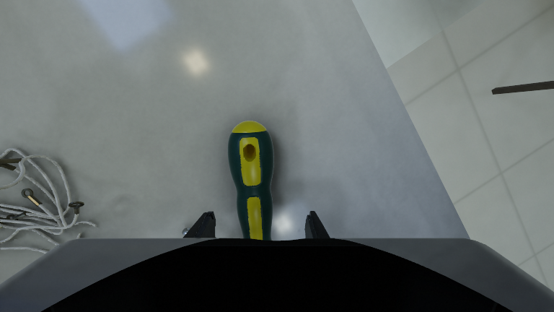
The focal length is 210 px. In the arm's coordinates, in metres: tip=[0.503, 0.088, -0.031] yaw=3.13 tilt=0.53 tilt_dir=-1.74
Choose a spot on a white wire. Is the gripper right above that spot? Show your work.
White wire: at (54, 192)
Spot straight below the gripper: (259, 205)
Gap right in the image ≈ -0.142 m
Gap up in the image ≈ 0.005 m
Image right, in the arm's axes = (cos(yaw), sin(yaw)) = (cos(3.13), sin(3.13)) = (-1.000, 0.012)
Image up, in the arm's axes = (-sin(yaw), cos(yaw)) = (-0.012, -1.000)
Move = gap right × image right + gap up × image up = -0.142 × (-1.000, 0.012) + 0.005 × (-0.012, -1.000) = (0.142, -0.007) m
Target = tip + move = (0.503, 0.088) + (0.142, -0.007) = (0.645, 0.081) m
Length of the move = √(0.142² + (-0.007)²) = 0.142 m
Lined up (within 0.02 m)? 0.142 ≥ 0.02, so no
